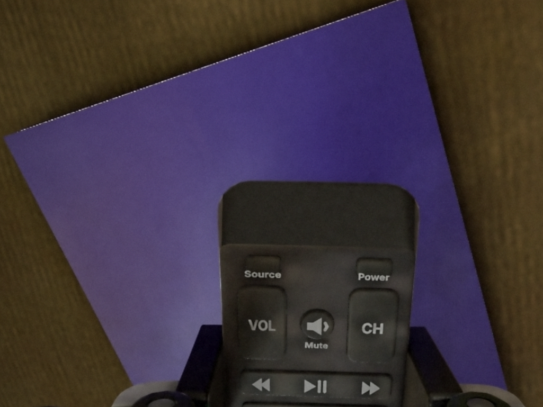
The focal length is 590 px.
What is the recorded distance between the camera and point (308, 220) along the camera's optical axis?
5.08 inches

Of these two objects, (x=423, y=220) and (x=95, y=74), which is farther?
(x=95, y=74)

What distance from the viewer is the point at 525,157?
0.20 meters

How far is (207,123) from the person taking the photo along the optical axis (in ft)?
0.69

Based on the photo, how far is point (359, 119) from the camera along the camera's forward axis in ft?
0.65

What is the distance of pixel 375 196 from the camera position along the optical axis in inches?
5.16

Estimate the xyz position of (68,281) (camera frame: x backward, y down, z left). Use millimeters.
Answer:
(-262, 34, 90)

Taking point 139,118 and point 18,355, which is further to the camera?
point 18,355

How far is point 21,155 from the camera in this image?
0.742 ft

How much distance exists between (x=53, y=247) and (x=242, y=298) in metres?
0.15

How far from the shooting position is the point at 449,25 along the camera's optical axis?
194 millimetres

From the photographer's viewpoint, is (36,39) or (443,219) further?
(36,39)

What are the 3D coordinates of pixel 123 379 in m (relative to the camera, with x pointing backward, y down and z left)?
(-0.275, 0.082, 0.069)

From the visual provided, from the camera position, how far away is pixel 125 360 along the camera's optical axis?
10.06 inches

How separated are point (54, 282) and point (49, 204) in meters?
0.05

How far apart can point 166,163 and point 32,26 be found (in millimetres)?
77

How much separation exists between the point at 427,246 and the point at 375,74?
0.07 meters
